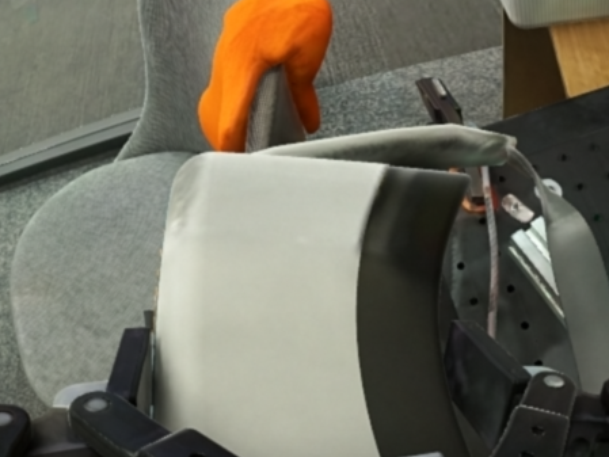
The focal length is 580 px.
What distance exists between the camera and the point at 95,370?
731 mm

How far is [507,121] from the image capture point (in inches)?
16.77

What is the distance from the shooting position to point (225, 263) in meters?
0.15

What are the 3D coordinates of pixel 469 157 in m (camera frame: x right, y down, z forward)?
(0.069, -0.029, 0.234)

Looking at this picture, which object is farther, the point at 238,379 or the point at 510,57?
the point at 510,57

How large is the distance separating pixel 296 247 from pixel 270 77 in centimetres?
33.3

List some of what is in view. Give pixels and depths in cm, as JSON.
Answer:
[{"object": "orange cloth", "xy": [300, 42], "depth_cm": 45.5}]

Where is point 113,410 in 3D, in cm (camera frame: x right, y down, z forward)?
(-3.6, 3.5, 10.3)

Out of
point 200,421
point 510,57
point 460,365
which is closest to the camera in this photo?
point 200,421

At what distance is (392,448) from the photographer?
0.14 m

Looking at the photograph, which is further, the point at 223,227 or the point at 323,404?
the point at 223,227

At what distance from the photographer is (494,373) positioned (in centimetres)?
13.9

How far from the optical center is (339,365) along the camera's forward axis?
0.15m

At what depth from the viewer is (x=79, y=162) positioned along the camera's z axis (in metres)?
1.64

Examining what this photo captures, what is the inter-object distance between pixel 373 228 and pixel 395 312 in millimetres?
27

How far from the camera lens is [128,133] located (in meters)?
1.57

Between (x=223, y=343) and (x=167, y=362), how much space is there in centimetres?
1.5

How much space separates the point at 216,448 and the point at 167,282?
7.1 centimetres
